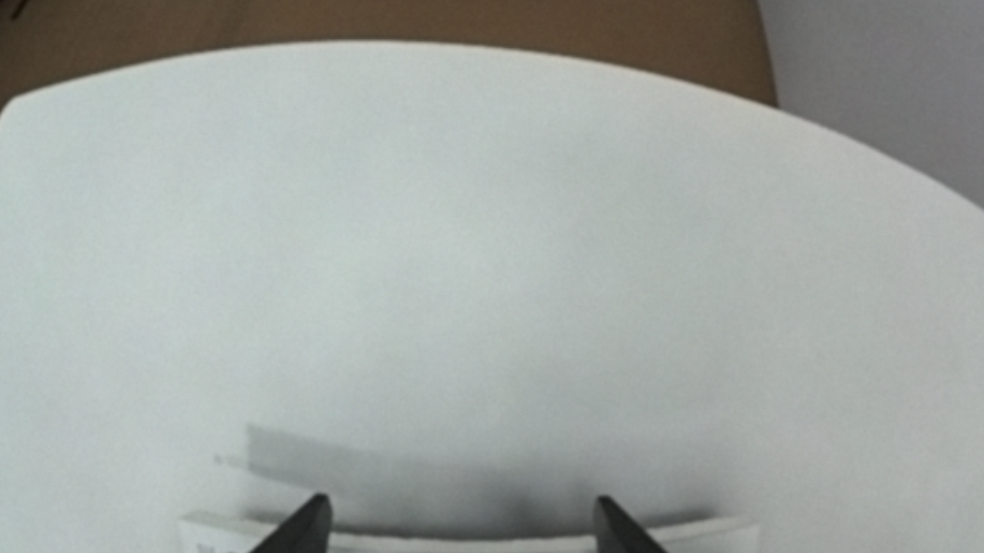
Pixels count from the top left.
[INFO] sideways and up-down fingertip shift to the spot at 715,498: 13.4 cm to the right, then 6.1 cm down
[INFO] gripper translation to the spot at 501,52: 2.0 cm to the right, then 16.3 cm up, then 17.0 cm forward
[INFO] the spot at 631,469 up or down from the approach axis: down
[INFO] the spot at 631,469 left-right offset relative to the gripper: 8.2 cm to the right
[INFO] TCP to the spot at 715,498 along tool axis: 5.0 cm
